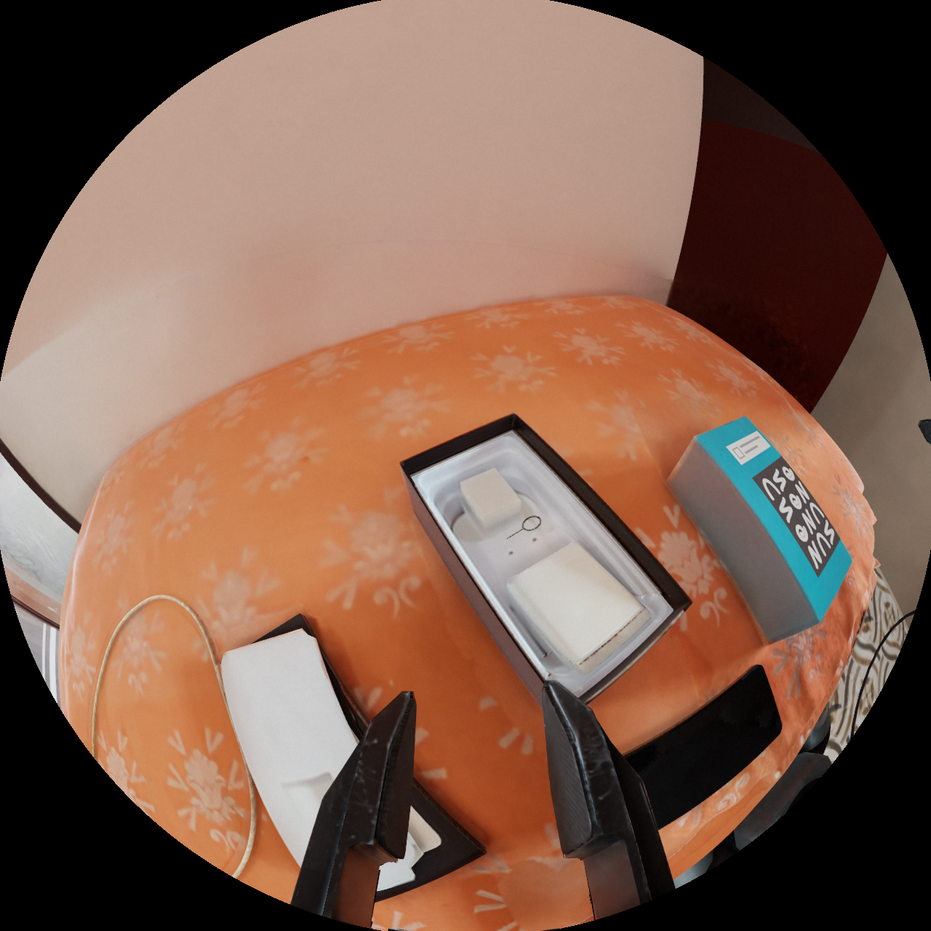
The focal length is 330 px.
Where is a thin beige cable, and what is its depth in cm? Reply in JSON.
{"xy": [214, 663], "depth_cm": 16.6}
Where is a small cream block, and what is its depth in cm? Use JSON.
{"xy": [489, 502], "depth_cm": 21.1}
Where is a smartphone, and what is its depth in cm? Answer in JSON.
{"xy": [724, 725], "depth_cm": 12.1}
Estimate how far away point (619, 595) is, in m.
0.17
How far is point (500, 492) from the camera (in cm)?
21.6
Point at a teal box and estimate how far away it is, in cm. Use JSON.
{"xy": [806, 558], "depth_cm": 14.0}
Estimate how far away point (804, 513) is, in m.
0.16
